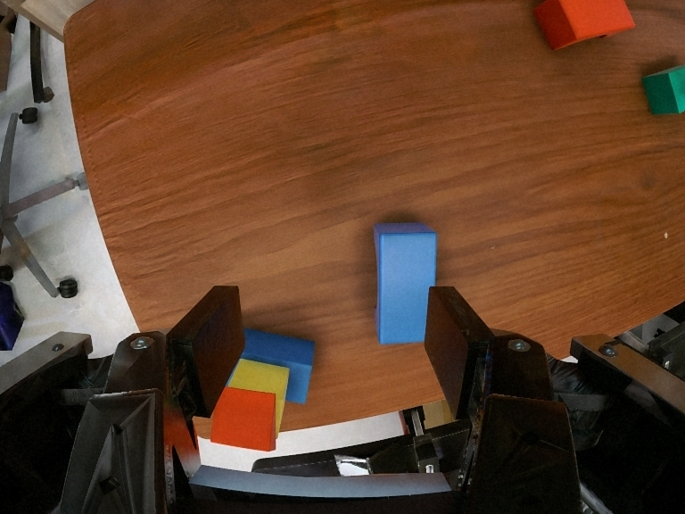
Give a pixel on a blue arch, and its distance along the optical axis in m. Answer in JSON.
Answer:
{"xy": [408, 309], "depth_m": 0.177}

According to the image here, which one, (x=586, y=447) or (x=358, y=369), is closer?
(x=586, y=447)

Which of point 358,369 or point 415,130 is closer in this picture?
point 415,130

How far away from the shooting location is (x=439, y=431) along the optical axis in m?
0.303

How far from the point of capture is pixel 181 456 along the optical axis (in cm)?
4.1

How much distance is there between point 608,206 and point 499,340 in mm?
208

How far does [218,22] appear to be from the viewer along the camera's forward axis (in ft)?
0.536

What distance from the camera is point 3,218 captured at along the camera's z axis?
0.756 metres

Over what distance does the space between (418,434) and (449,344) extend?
251 mm

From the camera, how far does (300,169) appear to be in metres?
0.188

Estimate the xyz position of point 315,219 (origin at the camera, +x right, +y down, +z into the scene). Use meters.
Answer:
(-0.015, -0.021, 0.195)

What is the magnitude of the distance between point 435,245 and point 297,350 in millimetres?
98

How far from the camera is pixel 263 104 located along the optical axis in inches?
6.99

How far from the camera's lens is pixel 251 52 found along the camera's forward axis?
169 mm

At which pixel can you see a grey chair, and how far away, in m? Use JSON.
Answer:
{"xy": [23, 203], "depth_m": 0.768}

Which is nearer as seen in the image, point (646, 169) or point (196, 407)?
point (196, 407)

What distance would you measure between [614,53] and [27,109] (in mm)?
1430

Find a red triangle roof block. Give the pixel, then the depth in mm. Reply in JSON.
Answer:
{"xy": [240, 424], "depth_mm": 147}

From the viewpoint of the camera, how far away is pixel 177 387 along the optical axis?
0.204 feet

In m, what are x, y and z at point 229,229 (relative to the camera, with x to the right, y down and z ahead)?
(-0.065, -0.016, 0.196)
